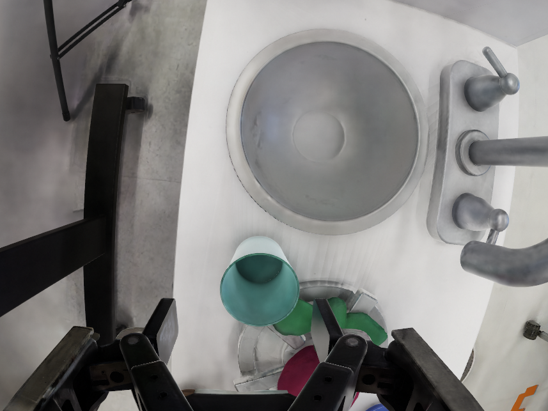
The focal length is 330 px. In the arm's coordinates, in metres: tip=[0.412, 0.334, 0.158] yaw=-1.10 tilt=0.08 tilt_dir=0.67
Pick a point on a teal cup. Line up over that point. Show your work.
Teal cup: pixel (260, 273)
Spot straight below the gripper: (247, 262)
Error right in the picture: about 0.010 m
Error up in the picture: about -0.009 m
Picture right, in the arm's axes = (cos(yaw), sin(yaw)) = (cos(-1.10), sin(-1.10)) = (0.454, -0.891)
Picture up, in the arm's axes = (-sin(yaw), cos(yaw)) = (0.891, 0.454)
Move = error right * picture right + error up * picture up = 0.010 * (0.454, -0.891) + (-0.009) * (0.891, 0.454) = (-0.003, -0.013) m
Target = tip + move = (0.412, 0.334) + (-0.003, -0.013) = (0.409, 0.321) m
Distance to move = sqrt((-0.003)^2 + (-0.013)^2) = 0.013 m
Lined up before the move (within 0.02 m)? 0.013 < 0.02, so yes
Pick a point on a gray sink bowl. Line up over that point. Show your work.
Gray sink bowl: pixel (307, 147)
Spot straight below the gripper: (247, 262)
Error right in the picture: about 0.054 m
Error up in the picture: about 0.093 m
Picture right, in the arm's axes = (cos(yaw), sin(yaw)) = (cos(-1.10), sin(-1.10)) = (0.454, -0.891)
Picture up, in the arm's axes = (-sin(yaw), cos(yaw)) = (0.891, 0.454)
Move = error right * picture right + error up * picture up = 0.054 * (0.454, -0.891) + 0.093 * (0.891, 0.454) = (0.107, -0.006) m
Target = tip + move = (0.412, 0.334) + (0.107, -0.006) = (0.519, 0.328) m
Distance to move = sqrt(0.107^2 + (-0.006)^2) = 0.107 m
Lined up before the move (within 0.02 m)? 0.107 >= 0.02, so no
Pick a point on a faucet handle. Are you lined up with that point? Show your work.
Faucet handle: pixel (463, 211)
Spot straight below the gripper: (247, 262)
Error right in the picture: about 0.168 m
Error up in the picture: about 0.045 m
Picture right, in the arm's axes = (cos(yaw), sin(yaw)) = (cos(-1.10), sin(-1.10)) = (0.454, -0.891)
Picture up, in the arm's axes = (-sin(yaw), cos(yaw)) = (0.891, 0.454)
Move = error right * picture right + error up * picture up = 0.168 * (0.454, -0.891) + 0.045 * (0.891, 0.454) = (0.116, -0.129) m
Target = tip + move = (0.412, 0.334) + (0.116, -0.129) = (0.528, 0.205) m
Distance to move = sqrt(0.116^2 + (-0.129)^2) = 0.173 m
Lined up (within 0.02 m)? 0.173 >= 0.02, so no
